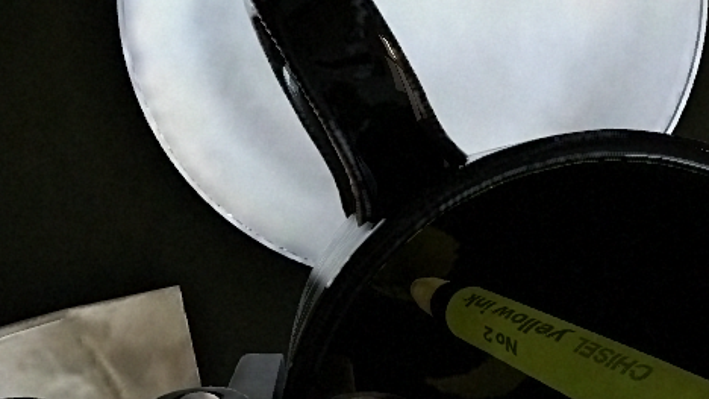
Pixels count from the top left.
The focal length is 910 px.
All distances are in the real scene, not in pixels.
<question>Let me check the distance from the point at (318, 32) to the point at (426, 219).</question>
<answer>32 mm</answer>
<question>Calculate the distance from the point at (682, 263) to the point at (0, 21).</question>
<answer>238 mm</answer>
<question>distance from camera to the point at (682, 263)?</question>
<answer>175 mm</answer>
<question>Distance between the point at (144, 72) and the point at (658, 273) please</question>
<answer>178 mm</answer>
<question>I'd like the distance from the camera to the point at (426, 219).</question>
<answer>115 mm</answer>
